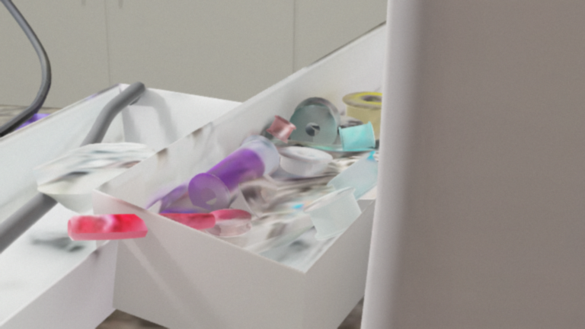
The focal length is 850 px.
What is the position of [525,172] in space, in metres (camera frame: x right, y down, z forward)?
(0.029, 0.001, 0.104)

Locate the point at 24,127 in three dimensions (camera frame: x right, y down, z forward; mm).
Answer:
(-103, -14, 326)

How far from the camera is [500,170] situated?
105 mm

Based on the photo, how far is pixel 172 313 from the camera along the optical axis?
0.798 feet

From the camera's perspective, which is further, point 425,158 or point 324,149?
point 324,149

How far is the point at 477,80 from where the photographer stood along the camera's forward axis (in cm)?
10.2

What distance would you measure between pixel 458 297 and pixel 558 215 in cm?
1.7

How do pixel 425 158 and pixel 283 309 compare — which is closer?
pixel 425 158

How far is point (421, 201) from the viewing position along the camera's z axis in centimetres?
10.8

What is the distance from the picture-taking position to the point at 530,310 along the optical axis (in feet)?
0.360

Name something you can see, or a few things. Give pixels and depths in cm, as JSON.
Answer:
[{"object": "small red cylinder", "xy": [282, 129], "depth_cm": 31.6}, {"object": "purple thread spool", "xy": [248, 156], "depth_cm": 28.4}, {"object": "white bobbin", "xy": [305, 166], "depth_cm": 30.2}, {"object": "red rod", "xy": [104, 225], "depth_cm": 23.2}, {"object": "small pink disc", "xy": [234, 225], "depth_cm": 25.5}, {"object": "translucent bobbin", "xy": [327, 224], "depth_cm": 25.7}]

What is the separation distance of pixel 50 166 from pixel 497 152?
7.79 inches

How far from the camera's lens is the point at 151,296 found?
0.245m

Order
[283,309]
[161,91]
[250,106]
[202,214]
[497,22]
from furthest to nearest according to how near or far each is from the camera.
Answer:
[161,91] → [250,106] → [202,214] → [283,309] → [497,22]

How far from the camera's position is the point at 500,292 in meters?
0.109

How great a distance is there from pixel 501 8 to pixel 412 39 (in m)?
0.011

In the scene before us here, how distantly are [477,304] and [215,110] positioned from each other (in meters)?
0.272

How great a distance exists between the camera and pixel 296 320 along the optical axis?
22.1 cm
